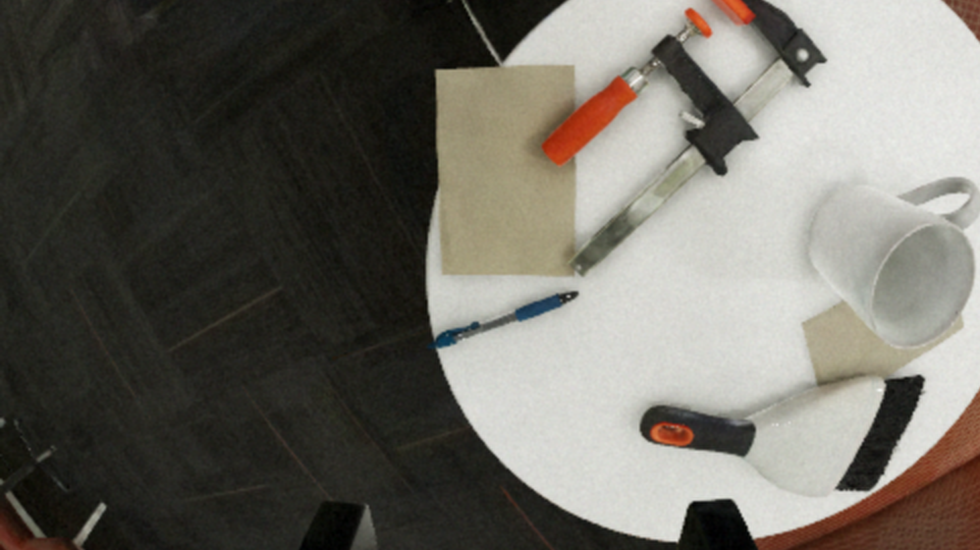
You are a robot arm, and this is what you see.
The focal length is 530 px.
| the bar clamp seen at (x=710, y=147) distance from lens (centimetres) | 36 |
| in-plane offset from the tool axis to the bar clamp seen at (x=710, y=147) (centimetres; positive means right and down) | 14, -4 |
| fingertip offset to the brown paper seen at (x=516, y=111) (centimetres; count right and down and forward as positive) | 0, -6, 34 |
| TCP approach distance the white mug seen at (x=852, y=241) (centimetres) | 23 |
